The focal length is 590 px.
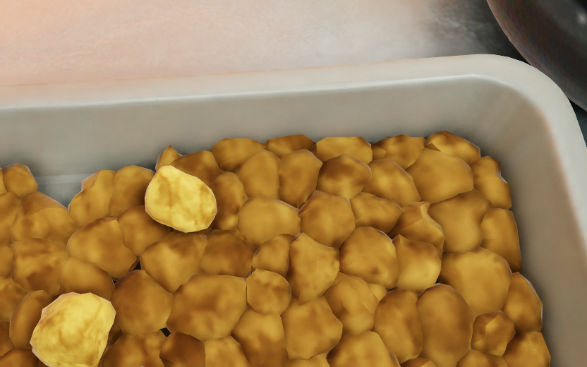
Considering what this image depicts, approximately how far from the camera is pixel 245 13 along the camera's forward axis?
32.9 cm

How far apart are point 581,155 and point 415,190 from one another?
6.6 cm

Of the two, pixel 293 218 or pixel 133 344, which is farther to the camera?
pixel 293 218

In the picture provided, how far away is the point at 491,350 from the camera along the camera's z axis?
0.246 metres

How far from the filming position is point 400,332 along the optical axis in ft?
0.795

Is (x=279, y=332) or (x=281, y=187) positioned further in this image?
(x=281, y=187)

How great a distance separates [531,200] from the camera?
262 millimetres

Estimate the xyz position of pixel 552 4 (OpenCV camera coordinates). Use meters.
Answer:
(0.111, -0.077, 0.264)

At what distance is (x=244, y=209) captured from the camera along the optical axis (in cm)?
26.0

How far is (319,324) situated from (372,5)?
0.609ft

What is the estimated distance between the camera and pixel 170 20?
0.324 m

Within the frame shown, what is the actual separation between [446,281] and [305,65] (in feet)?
0.434

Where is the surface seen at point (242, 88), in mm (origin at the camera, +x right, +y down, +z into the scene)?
(-22, -41, 254)

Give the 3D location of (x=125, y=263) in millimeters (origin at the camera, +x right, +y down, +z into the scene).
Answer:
(-72, 34, 249)

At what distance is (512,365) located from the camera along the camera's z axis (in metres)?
0.242

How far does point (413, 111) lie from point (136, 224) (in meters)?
0.134

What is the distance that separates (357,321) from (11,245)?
0.152 meters

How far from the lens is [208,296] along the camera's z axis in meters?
0.241

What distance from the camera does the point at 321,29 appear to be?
32.7cm

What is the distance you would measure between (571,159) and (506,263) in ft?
0.164

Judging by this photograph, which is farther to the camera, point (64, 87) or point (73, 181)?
point (73, 181)
